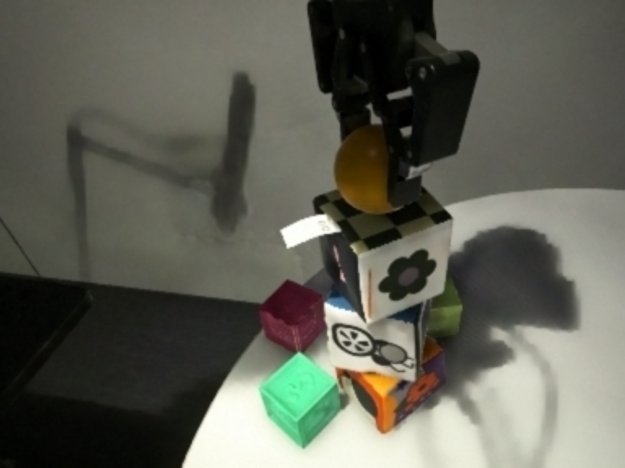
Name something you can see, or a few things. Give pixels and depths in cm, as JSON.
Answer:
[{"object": "mint green cube", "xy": [310, 410], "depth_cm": 43.1}, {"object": "square plush toy", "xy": [375, 345], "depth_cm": 37.8}, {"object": "round fruit", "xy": [357, 187], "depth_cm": 29.3}, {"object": "pink cube", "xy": [300, 320], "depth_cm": 50.2}]

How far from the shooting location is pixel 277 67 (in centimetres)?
102.5

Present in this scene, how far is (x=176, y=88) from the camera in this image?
3.713ft

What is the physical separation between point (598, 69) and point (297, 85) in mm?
613

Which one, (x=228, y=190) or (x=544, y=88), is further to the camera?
(x=228, y=190)

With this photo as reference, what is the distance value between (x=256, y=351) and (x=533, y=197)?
0.489m

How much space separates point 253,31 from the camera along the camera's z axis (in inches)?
38.93

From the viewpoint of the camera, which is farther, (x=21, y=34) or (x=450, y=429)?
(x=21, y=34)

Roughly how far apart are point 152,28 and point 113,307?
1006 mm

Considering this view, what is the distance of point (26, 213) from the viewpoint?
5.251 ft

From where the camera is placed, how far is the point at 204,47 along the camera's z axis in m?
1.044

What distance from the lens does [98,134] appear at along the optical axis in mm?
1292

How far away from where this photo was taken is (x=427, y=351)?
424 millimetres

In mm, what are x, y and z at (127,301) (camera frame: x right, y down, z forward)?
(-646, 239, 1690)

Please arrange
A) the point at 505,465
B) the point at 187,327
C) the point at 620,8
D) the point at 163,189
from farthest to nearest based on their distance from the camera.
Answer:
the point at 187,327
the point at 163,189
the point at 620,8
the point at 505,465

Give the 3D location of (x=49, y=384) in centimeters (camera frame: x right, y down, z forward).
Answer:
(-78.4, 45.2, 145.9)

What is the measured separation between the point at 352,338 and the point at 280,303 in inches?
6.38

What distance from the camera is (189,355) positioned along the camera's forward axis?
147.5 centimetres
